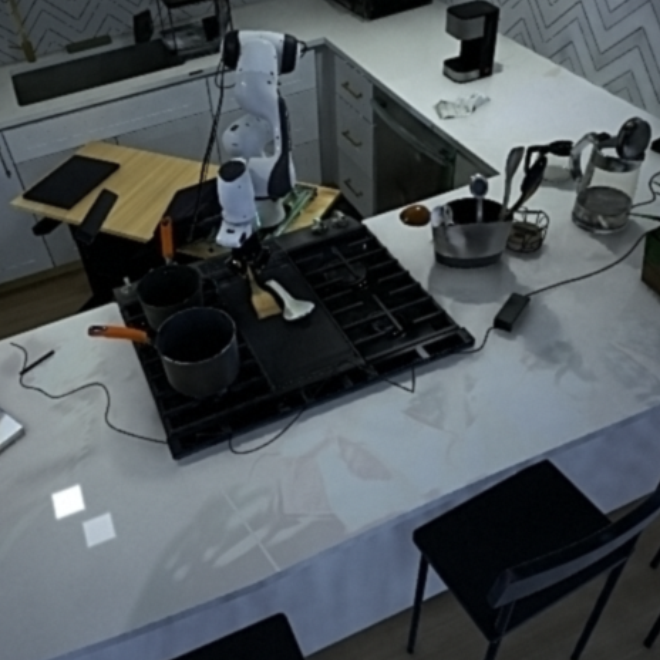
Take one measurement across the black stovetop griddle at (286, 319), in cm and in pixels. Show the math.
Physical size ≈ 23.5 cm
Edges: (245, 342), (321, 301)
Size in pixels = √((321 - 245)² + (342 - 301)²) = 86 px
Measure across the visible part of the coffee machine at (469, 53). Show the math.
Physical size ≈ 29.5 cm
Edges: (468, 82), (473, 0)
Size in pixels = √((473 - 468)² + (82 - 0)²) = 82 px
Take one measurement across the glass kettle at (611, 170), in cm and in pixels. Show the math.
Physical size ≈ 20.5 cm
Edges: (569, 159), (638, 178)
Size in pixels = √((638 - 569)² + (178 - 159)²) = 72 px
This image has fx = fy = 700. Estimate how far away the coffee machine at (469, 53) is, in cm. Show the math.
Depth = focal length · physical size / size in pixels = 700 · 29.5 / 82 = 251.8 cm
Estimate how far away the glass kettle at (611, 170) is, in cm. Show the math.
Depth = focal length · physical size / size in pixels = 700 · 20.5 / 72 = 199.3 cm
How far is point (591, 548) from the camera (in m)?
1.269
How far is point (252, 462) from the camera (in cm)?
152.6
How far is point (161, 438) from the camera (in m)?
1.602
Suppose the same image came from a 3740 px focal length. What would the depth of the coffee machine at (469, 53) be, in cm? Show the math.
Depth = focal length · physical size / size in pixels = 3740 · 29.5 / 82 = 1345.5 cm
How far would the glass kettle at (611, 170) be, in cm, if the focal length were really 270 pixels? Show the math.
Depth = focal length · physical size / size in pixels = 270 · 20.5 / 72 = 76.9 cm
